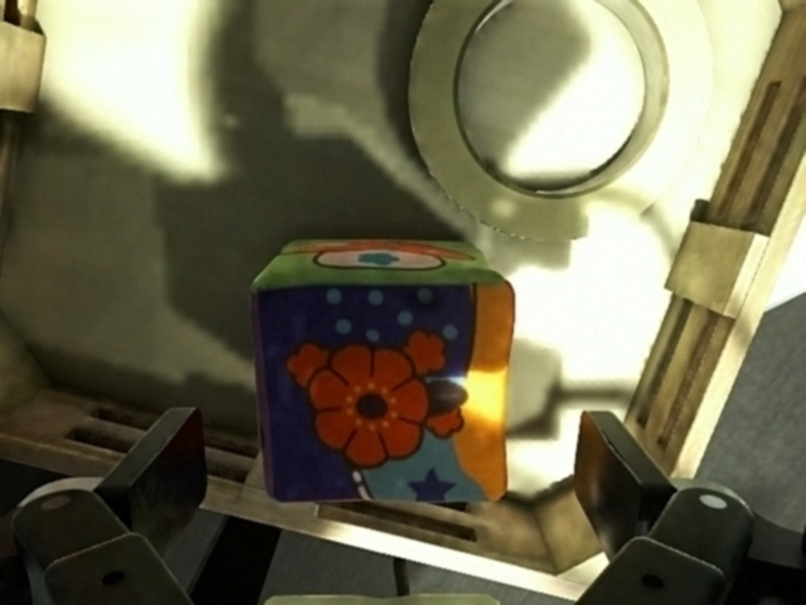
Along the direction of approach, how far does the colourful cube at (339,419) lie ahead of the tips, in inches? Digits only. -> 1.4
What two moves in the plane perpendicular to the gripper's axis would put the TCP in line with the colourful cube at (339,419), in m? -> left 0.017, then down 0.015
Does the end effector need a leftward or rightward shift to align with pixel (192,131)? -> left
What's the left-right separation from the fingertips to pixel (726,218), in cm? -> right 13.4
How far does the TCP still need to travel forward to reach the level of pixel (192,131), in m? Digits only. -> 0.112
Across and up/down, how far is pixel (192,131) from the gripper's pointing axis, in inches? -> left 3.3, then up 3.0
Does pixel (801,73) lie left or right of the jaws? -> right
